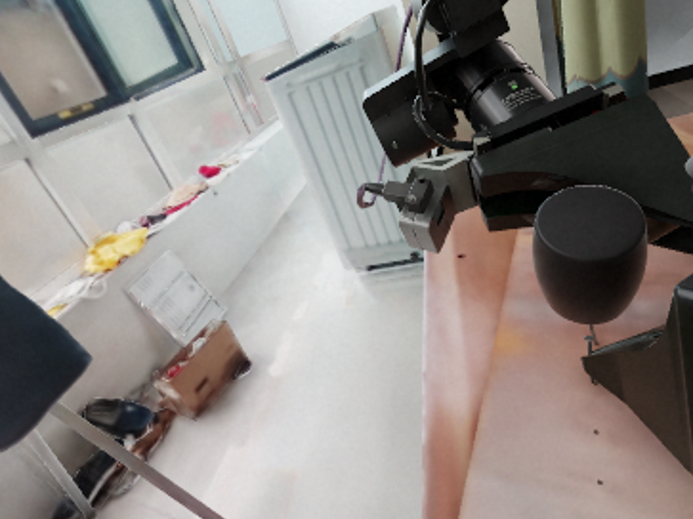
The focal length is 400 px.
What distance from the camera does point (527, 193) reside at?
28.7cm

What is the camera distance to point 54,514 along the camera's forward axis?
1.212m

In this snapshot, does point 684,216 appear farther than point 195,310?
No

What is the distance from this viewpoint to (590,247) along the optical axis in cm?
20.0

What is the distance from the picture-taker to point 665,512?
206mm

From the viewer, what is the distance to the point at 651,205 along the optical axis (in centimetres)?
22.2

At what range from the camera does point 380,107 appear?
1.060 ft

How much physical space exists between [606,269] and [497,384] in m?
0.119

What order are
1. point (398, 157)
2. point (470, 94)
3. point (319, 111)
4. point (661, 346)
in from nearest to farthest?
point (661, 346), point (470, 94), point (398, 157), point (319, 111)

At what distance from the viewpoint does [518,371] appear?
29.1 cm

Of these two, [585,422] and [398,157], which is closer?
[585,422]

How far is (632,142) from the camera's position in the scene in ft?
0.748

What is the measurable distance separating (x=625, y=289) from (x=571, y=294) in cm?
2.4

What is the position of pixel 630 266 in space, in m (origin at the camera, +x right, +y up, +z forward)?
(0.136, -0.002, 0.203)

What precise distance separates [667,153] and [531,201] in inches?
3.02

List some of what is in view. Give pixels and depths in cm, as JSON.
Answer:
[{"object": "yellow bag", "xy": [104, 247], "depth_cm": 165.1}, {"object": "dark shoe", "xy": [107, 415], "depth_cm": 134.9}, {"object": "cardboard box", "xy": [182, 378], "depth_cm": 136.5}, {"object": "rubber mallet", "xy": [594, 266], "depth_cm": 20.0}]

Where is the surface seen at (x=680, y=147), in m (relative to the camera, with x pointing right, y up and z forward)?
(0.178, 0.061, 0.222)

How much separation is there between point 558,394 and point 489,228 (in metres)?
0.115
